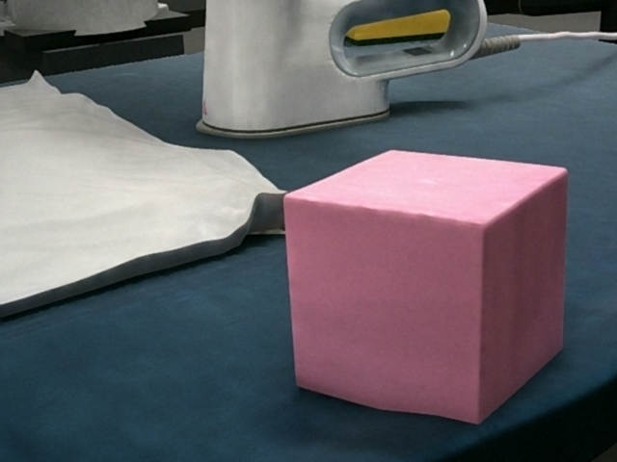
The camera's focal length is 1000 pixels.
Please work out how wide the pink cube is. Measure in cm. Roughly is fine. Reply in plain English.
Something like 10 centimeters.
